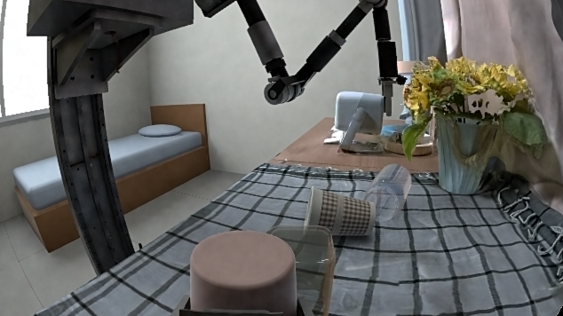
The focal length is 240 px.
- Should you shift left or right to be lined up with the clear cup near x=384, y=187?
- Right
- Which of the yellow flower bouquet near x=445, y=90 and the brown checked paper cup near x=337, y=210 has the smaller distance to the fingertips?
- The brown checked paper cup
- Robot self-check: advance 500 mm in gripper direction; still short of the clear cup near x=384, y=187? Reply YES or NO.
- NO
